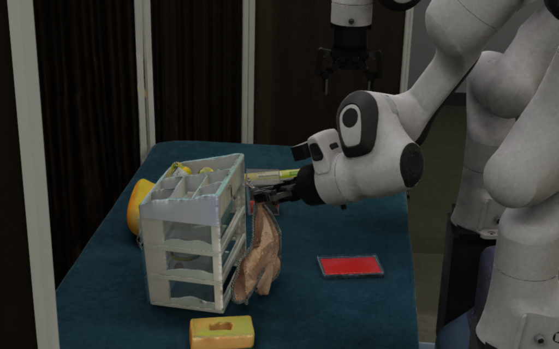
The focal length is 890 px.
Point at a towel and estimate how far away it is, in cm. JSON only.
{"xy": [259, 256], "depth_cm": 164.8}
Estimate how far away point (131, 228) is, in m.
1.930
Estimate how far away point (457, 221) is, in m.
2.045
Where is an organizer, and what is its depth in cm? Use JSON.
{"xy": [173, 256], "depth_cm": 166.4}
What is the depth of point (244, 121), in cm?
296.5
